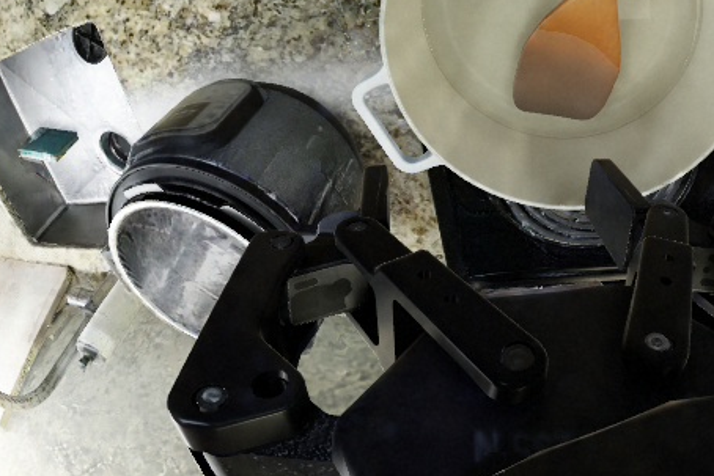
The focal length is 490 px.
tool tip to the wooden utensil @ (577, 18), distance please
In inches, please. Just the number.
8.6
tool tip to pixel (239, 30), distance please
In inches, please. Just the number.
16.4
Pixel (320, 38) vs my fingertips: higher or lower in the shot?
higher
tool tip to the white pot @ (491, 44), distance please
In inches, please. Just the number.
8.9
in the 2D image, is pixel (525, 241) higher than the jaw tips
no
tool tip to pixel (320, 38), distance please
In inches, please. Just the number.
14.4
